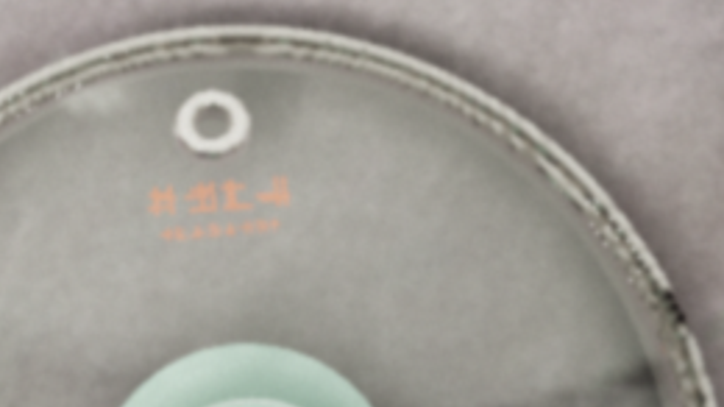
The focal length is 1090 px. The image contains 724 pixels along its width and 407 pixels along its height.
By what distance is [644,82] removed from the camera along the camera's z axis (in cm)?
21.0

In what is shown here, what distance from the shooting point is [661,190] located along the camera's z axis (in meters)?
0.21

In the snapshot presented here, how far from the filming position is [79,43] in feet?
0.66

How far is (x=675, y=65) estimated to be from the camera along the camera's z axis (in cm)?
21.1
